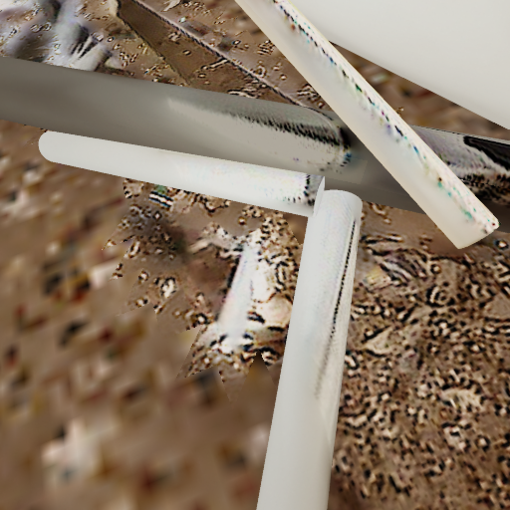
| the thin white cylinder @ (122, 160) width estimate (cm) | 2 |
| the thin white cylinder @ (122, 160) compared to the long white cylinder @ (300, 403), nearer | long white cylinder |
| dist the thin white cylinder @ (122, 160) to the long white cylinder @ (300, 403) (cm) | 18 |
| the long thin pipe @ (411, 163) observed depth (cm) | 14 |
